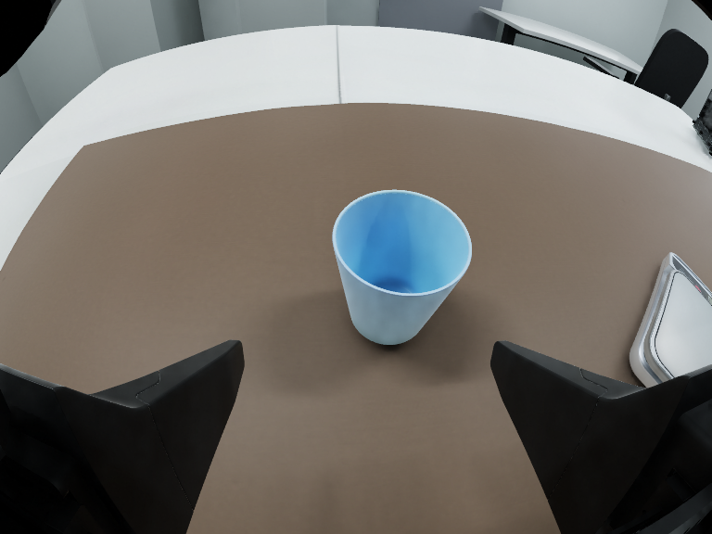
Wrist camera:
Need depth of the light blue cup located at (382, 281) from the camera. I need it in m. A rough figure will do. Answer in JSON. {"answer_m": 0.25}
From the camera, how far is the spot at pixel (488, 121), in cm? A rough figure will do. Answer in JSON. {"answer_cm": 44}
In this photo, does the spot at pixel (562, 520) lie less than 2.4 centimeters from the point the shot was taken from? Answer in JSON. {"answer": false}
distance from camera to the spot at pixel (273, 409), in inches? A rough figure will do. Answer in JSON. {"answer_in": 8}
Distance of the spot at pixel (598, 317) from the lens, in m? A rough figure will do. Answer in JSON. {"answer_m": 0.24}
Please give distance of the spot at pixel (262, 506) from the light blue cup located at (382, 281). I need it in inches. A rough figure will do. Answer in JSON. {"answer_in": 7}
